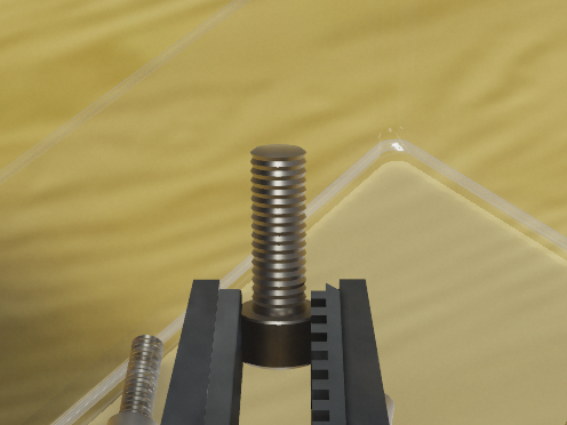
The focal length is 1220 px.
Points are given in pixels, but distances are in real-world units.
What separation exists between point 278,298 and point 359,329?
0.013 metres

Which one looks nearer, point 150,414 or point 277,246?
point 277,246

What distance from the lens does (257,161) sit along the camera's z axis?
0.519ft

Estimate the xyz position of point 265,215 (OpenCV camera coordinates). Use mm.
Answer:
(-2, 0, 159)

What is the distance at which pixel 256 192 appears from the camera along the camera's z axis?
159 millimetres

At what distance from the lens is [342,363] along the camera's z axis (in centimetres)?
14.8

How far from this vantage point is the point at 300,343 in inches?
6.33

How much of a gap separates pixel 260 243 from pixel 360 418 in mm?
32

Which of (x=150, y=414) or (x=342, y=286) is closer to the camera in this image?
(x=342, y=286)

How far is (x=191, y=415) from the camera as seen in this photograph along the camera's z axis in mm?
139

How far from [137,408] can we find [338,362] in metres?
0.085

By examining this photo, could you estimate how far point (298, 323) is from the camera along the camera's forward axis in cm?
16.0

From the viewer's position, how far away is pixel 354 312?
158mm

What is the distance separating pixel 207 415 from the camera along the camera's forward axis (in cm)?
14.0

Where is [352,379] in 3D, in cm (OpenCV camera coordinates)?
(0.8, 2.0, 14.5)

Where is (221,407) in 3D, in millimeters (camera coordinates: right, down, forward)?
(-7, 23, 141)

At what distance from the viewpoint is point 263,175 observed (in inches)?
6.21

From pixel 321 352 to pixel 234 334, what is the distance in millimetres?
12
